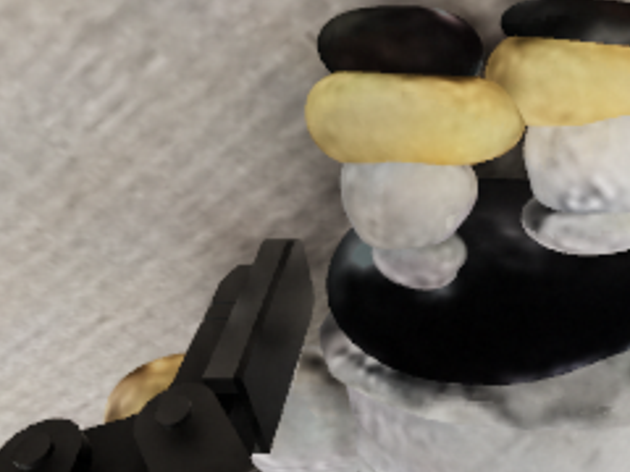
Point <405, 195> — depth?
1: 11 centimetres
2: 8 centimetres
1
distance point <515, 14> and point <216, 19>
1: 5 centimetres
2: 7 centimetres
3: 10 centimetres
2
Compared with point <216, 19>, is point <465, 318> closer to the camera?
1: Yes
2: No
1
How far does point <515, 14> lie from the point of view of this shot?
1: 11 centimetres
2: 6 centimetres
1
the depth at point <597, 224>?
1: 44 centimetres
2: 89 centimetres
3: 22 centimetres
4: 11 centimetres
4
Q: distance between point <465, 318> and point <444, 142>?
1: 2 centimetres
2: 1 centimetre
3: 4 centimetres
3
